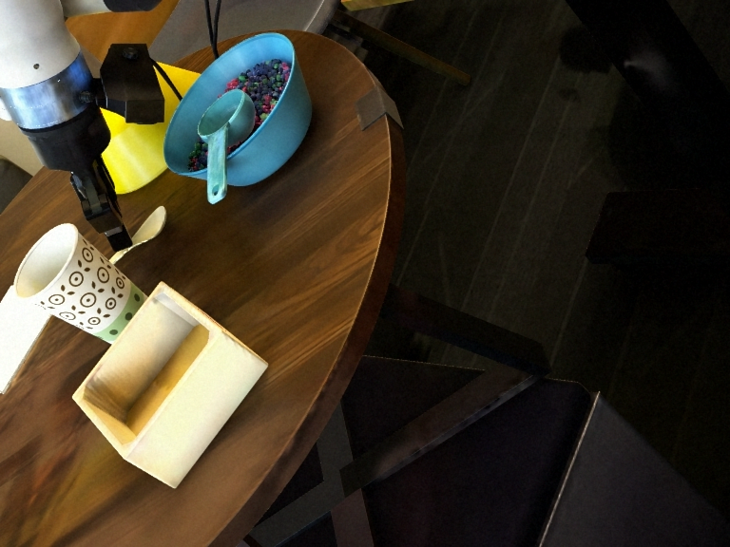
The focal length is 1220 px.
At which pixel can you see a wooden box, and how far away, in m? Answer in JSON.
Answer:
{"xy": [194, 375], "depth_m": 1.010}

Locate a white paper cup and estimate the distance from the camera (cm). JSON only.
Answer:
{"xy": [107, 293], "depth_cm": 117.3}

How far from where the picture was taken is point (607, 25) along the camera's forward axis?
1.72m

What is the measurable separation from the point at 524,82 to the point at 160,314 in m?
1.83

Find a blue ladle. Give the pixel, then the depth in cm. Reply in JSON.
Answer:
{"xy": [222, 116], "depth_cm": 123.2}

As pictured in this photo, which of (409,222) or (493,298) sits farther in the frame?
(409,222)

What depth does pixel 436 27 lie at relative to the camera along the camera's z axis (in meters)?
3.14

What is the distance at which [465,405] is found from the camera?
1.46 m

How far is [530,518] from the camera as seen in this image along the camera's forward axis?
1.34 meters

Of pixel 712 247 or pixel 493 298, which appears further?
pixel 493 298

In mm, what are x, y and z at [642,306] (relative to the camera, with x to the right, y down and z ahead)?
(502, 59, 2220)

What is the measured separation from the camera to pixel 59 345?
129.9cm

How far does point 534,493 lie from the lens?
1.35 m

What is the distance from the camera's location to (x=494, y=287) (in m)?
2.48

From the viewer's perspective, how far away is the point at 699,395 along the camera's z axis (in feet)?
6.69

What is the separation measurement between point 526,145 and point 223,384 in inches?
68.66

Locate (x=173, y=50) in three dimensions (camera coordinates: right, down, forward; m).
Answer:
(-0.451, -0.525, 2.884)

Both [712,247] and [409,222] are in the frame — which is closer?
[712,247]

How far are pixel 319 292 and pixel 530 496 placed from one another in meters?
0.43

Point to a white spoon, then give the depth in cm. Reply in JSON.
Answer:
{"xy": [160, 219], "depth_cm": 129.7}

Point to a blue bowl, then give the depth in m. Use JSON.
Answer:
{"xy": [292, 127], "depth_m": 1.178}

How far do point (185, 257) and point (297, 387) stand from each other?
0.28 m
